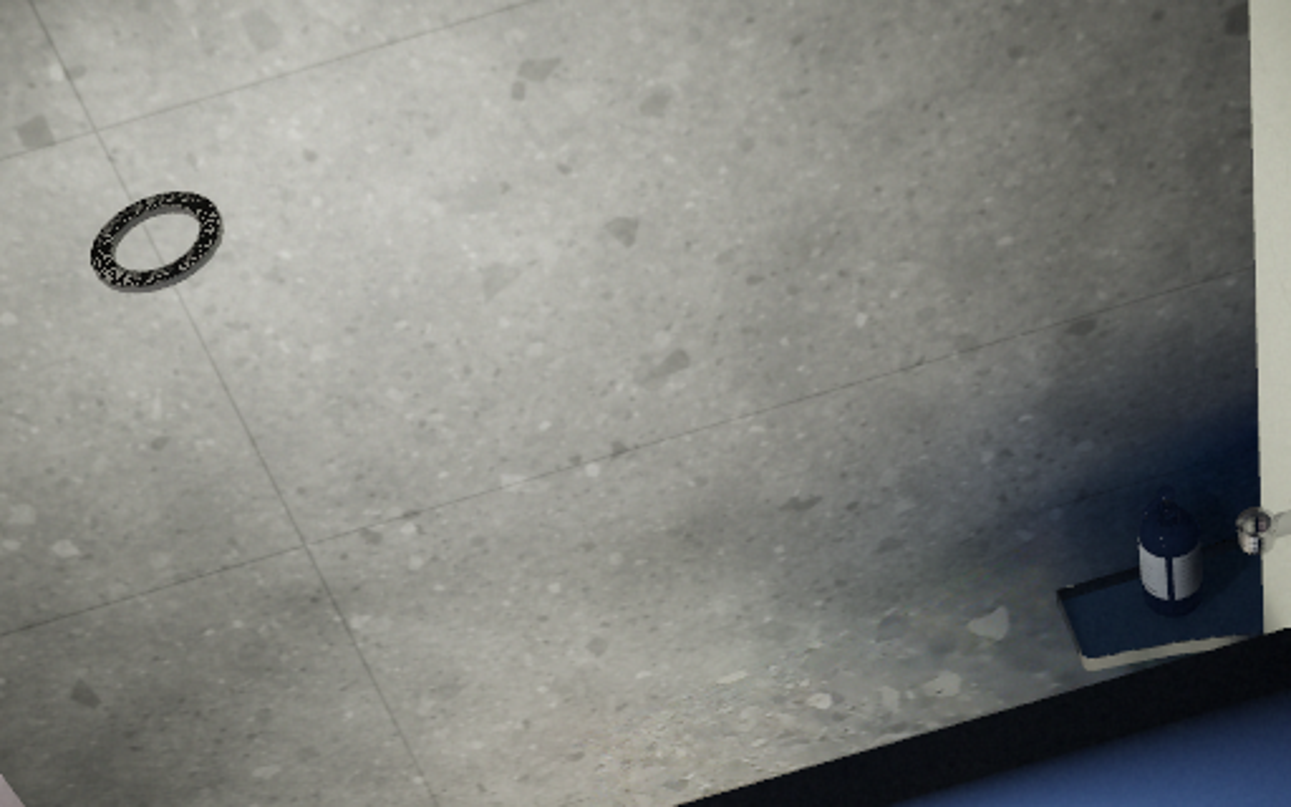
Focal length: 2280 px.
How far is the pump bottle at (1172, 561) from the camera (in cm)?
264.8
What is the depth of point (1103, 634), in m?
2.76
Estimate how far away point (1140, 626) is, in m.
2.76
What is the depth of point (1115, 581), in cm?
280.0
